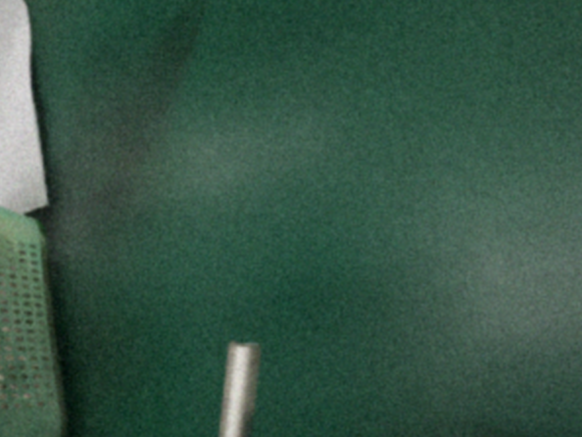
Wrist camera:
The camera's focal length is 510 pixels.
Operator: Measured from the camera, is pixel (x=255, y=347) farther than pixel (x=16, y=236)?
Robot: nope
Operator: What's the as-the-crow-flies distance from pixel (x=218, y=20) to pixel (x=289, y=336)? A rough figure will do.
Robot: 6 inches
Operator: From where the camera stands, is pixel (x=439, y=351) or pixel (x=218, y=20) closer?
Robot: pixel (x=439, y=351)
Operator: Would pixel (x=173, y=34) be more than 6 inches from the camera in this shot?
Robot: yep
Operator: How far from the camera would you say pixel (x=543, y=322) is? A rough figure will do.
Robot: 5 inches
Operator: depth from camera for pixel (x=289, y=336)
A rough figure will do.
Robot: 7 inches
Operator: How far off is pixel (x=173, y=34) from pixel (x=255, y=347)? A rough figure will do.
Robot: 9 inches
